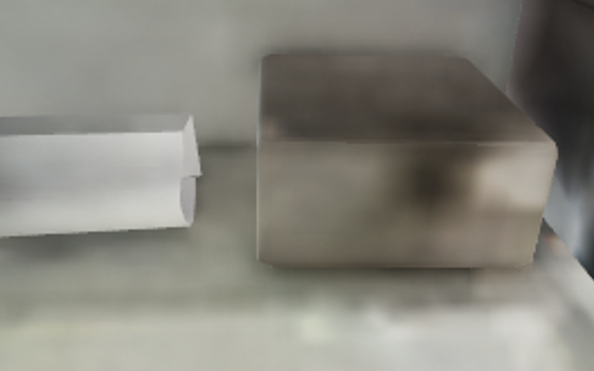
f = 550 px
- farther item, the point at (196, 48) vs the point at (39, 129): point at (196, 48)
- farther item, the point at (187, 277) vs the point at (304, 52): point at (304, 52)
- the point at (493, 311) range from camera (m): 0.29
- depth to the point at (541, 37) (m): 0.32
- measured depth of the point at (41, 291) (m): 0.29
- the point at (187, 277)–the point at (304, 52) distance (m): 0.18
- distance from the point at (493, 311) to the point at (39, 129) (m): 0.25
